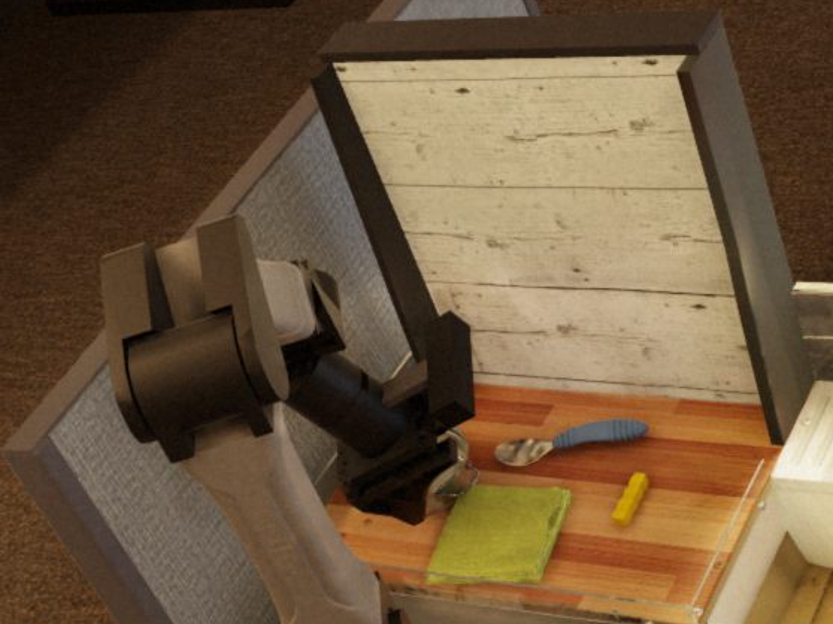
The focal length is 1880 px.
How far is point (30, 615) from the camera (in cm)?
249.0
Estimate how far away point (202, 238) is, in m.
1.149
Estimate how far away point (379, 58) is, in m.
1.502
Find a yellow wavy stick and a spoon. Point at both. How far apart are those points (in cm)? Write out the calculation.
Yellow wavy stick: pixel (632, 490), depth ≈ 152.9 cm
Spoon: pixel (599, 430), depth ≈ 159.2 cm
Gap in the image plane ≈ 5.1 cm
Depth gap = 159.2 − 152.9 = 6.3 cm
Straight-line distance = √(gap in the image plane² + depth gap²) = √(5.1² + 6.3²) = 8.1 cm
